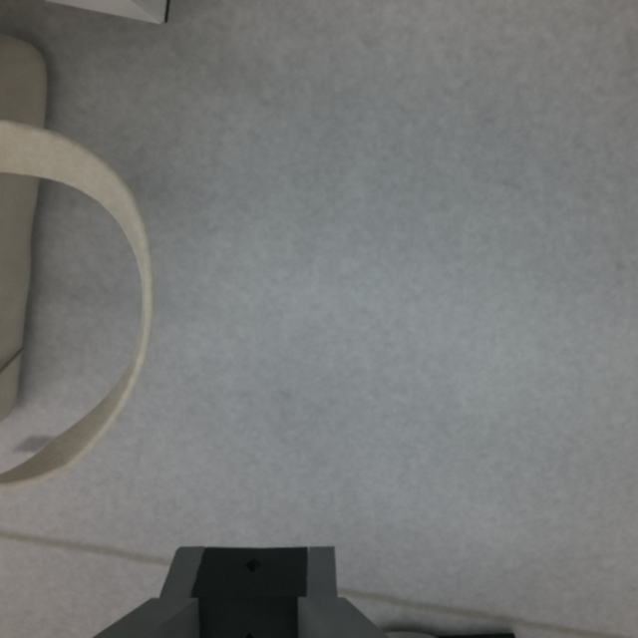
Question: Quick check: fingertips to the beige fabric basket seen at (31, 161), along the approach axis, how far?
(A) 7.3 cm
(B) 12.6 cm
Answer: (B) 12.6 cm

Question: the depth at the surface at (427, 318)?
(A) 86.1 cm
(B) 9.9 cm
(C) 20.4 cm
(D) 41.9 cm
Answer: (D) 41.9 cm

Question: The beige fabric basket seen at (31, 161): lateral and vertical shift needed to align the TCP?
(A) right 8.9 cm and up 7.7 cm
(B) left 8.9 cm and down 7.7 cm
(C) right 8.9 cm and down 7.7 cm
(D) left 8.9 cm and up 7.7 cm
Answer: (D) left 8.9 cm and up 7.7 cm

Question: How much more forward travel do the fingers need to be level with the surface at (445, 632)?
(A) 30.0 cm
(B) 56.8 cm
Answer: (A) 30.0 cm

Question: Must the end effector translate rightward to align with the surface at (585, 33)?
(A) Yes
(B) No
Answer: (A) Yes

Question: Does the surface at (427, 318) appear on the right-hand side relative to the gripper?
(A) No
(B) Yes
Answer: (B) Yes

Question: What's the sideways correction so the jaws line up with the surface at (445, 632)?
(A) left 10.1 cm
(B) right 10.1 cm
Answer: (B) right 10.1 cm

Question: Up or down in the image to point at the surface at (445, 632)?
(A) up
(B) down
Answer: (B) down

